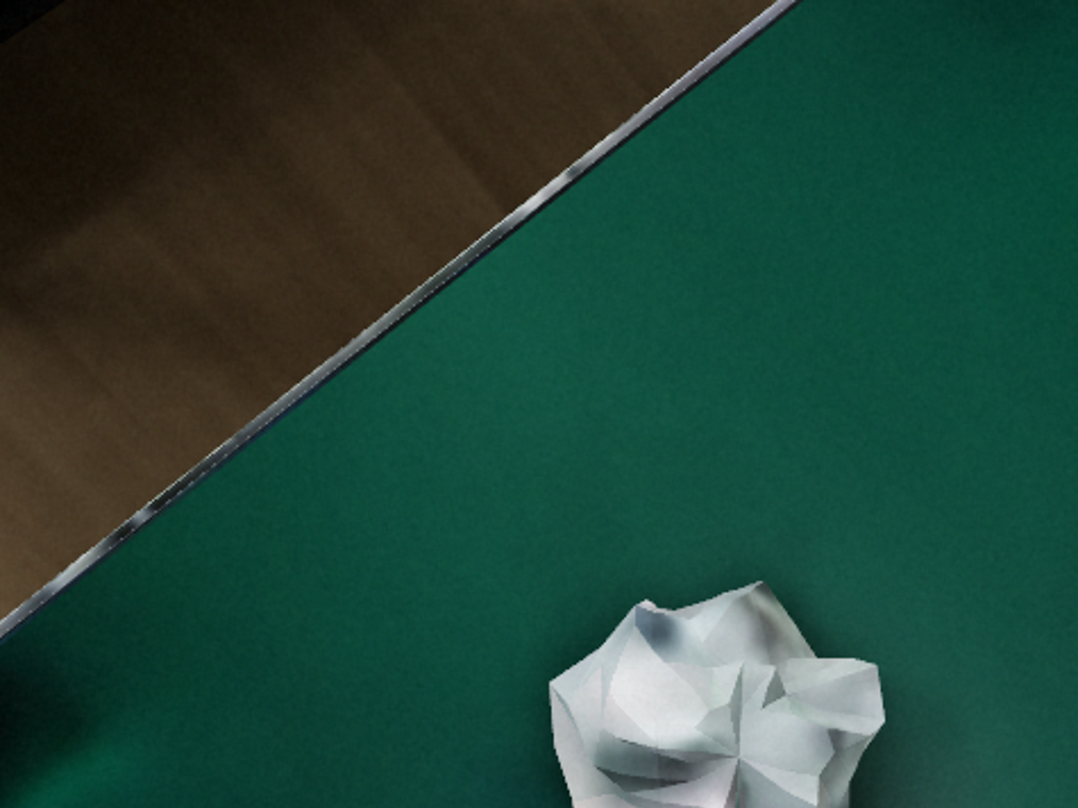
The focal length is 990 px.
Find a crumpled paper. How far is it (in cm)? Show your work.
Pixel: (729, 786)
Endpoints: (565, 776), (885, 719)
Apparent size = √((885 - 565)² + (776 - 719)²) = 325 px
Real size ≈ 8.5 cm
Depth = focal length × real size / apparent size = 990 × 8.5 / 325 = 25.9 cm
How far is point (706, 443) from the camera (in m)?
0.281
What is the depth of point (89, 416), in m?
0.875
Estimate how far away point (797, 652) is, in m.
0.273
